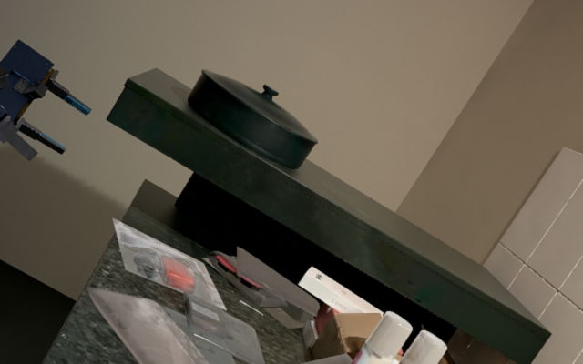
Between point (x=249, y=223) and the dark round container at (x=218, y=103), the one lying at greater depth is point (x=249, y=223).
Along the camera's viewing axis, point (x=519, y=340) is 1.6 m out.
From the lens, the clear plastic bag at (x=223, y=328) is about 1.3 m away.
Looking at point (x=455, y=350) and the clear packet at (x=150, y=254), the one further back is point (x=455, y=350).
